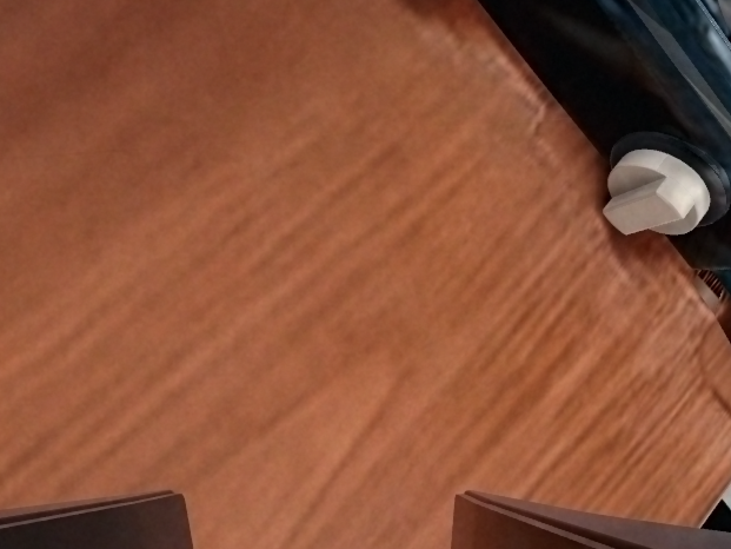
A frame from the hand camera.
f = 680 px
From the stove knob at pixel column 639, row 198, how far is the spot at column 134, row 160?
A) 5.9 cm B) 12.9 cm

B

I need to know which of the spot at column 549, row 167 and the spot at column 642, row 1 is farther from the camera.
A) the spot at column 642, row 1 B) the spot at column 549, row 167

B

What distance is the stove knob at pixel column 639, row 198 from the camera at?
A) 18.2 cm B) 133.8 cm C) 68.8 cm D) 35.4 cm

A

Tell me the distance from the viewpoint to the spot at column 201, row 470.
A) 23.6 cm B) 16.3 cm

B

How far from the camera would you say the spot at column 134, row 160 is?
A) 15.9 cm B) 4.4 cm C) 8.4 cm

A

